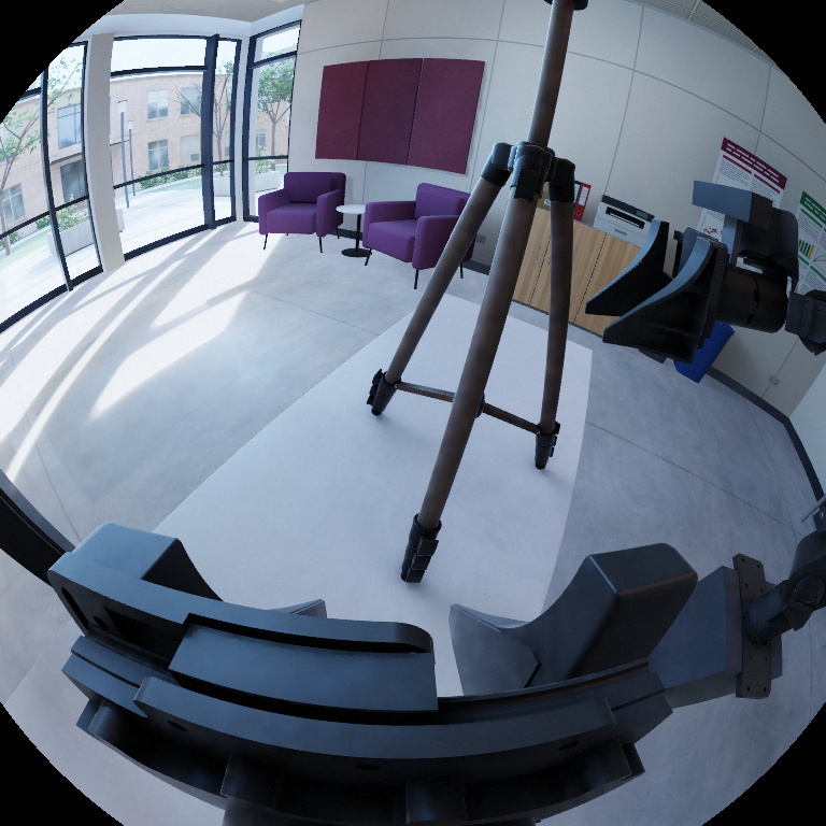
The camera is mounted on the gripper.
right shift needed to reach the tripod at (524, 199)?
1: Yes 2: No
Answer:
1
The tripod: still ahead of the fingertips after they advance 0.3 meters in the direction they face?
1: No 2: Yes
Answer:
1
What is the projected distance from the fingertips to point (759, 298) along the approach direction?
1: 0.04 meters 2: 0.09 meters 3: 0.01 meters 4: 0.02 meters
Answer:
2
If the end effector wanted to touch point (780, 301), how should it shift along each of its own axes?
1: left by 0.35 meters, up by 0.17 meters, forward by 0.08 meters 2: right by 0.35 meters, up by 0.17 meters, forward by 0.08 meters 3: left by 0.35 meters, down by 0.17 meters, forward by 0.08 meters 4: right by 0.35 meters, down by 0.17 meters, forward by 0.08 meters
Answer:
2
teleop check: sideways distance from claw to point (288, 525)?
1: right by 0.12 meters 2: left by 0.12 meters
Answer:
2
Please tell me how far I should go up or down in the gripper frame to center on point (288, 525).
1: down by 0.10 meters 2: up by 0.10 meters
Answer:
1
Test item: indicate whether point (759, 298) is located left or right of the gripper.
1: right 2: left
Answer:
1
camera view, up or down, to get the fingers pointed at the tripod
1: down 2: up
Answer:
2
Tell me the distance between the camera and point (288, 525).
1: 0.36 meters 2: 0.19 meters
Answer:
1
